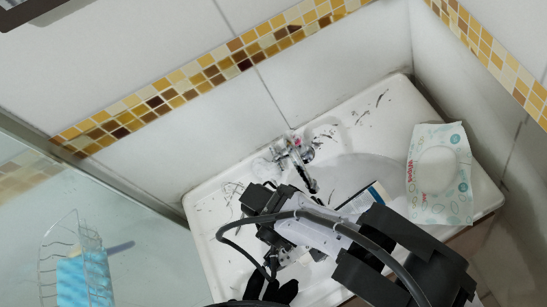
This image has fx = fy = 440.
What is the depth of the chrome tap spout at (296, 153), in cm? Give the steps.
Actual size ≈ 11.6 cm
Edges: (287, 130), (313, 193)
Apparent size = √((313 − 287)² + (193 − 130)²) = 68 px
Distance from the camera = focal length × actual size ÷ apparent size = 440 × 11.6 ÷ 68 = 75.1 cm
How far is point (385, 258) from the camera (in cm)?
40.2
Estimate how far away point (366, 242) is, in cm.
42.8
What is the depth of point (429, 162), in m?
0.83
